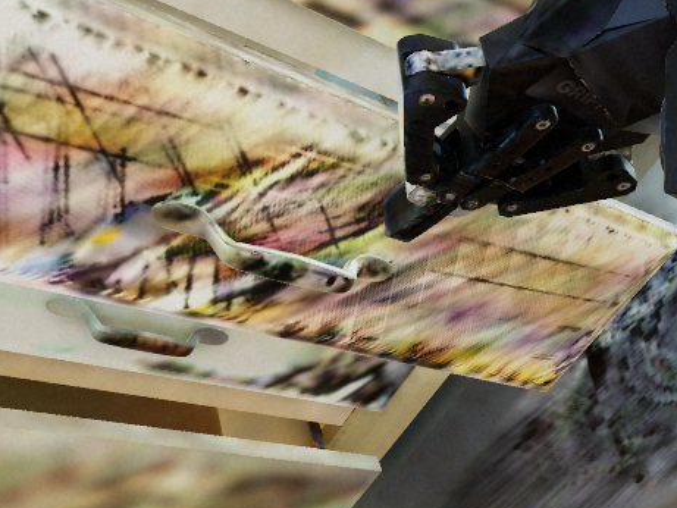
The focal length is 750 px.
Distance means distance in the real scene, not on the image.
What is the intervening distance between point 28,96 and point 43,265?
82mm

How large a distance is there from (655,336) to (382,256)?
43.1 centimetres

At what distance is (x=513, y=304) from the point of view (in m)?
0.436

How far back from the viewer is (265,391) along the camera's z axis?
597 mm

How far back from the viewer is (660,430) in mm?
823

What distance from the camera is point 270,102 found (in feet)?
1.015

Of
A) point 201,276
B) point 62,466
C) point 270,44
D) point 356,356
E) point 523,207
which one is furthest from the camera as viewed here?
point 356,356

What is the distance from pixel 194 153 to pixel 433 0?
7.41 inches

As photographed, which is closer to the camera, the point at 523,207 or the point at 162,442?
the point at 523,207

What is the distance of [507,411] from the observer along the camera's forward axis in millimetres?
713

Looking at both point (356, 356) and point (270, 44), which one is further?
point (356, 356)

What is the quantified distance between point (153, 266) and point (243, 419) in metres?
0.485

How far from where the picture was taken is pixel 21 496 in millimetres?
528

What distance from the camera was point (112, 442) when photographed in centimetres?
52.1

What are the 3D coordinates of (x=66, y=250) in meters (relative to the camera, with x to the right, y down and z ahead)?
(-0.120, -0.002, 0.326)

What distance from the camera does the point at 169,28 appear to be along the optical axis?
0.923 feet

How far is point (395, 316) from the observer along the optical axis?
414mm

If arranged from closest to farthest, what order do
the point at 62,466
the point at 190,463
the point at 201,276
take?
the point at 201,276 → the point at 62,466 → the point at 190,463

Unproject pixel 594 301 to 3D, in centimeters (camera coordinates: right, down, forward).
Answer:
(15.5, 2.9, 45.6)

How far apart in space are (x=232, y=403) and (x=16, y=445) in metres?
0.179

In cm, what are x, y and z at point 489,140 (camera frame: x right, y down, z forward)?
(5.9, -4.4, 29.0)

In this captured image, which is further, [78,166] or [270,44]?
[270,44]

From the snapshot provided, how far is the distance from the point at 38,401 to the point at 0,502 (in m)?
0.136
